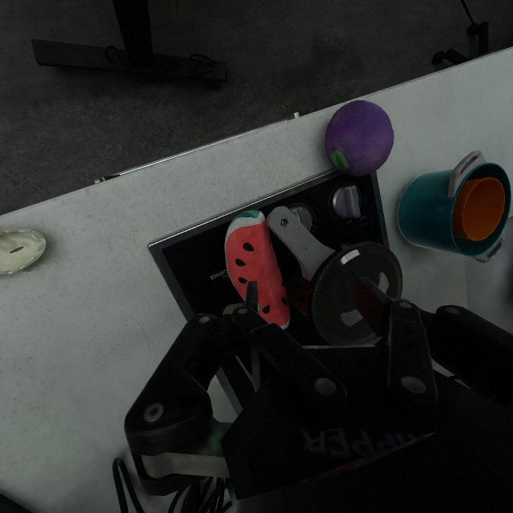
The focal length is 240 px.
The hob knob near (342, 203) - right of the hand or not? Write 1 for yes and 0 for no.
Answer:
1
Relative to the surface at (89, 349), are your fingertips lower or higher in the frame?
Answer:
The fingertips are higher in the frame.
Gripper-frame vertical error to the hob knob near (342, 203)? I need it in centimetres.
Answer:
Shift 4.3 centimetres up.
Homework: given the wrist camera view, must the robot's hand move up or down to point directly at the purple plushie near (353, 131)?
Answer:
That's a move up.
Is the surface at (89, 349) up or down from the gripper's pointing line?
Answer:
Go down.
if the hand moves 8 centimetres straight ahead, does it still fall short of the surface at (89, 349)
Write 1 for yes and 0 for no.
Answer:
0
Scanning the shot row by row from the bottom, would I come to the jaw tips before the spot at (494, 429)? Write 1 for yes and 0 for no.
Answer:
0.
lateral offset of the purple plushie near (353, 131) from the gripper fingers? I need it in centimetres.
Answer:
Close to 6.4 centimetres right.
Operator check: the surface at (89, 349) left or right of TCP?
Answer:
Hmm, left.
